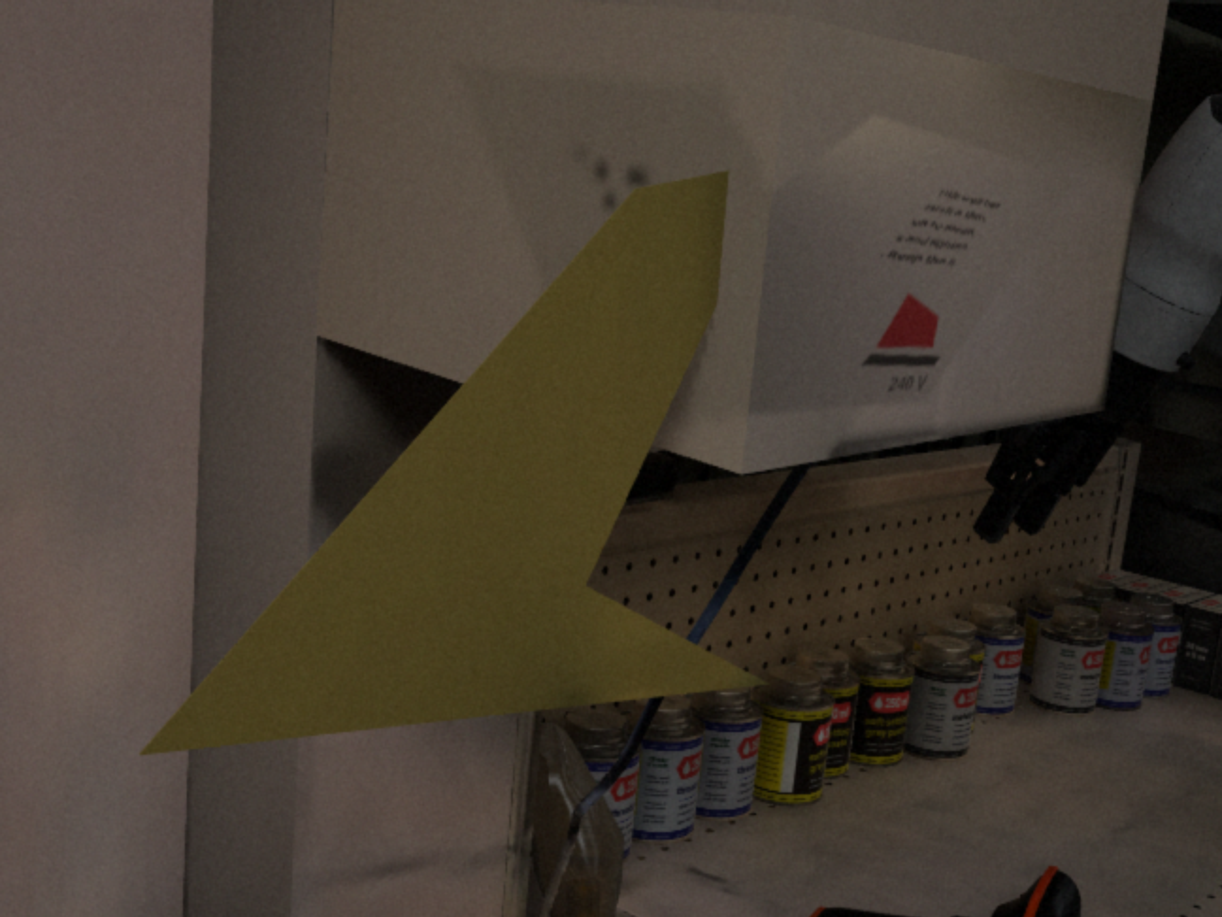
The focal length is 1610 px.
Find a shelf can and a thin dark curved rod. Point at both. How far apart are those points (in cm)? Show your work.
Shelf can: pixel (1062, 687), depth ≈ 154.3 cm
Thin dark curved rod: pixel (581, 804), depth ≈ 90.8 cm
Offset across the image ≈ 40.5 cm
Depth offset = 154.3 − 90.8 = 63.5 cm
Total distance = √(offset across the image² + depth offset²) = √(40.5² + 63.5²) = 75.3 cm
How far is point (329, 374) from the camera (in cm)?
77.8
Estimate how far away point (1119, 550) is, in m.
1.81
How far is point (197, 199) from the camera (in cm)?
80.0
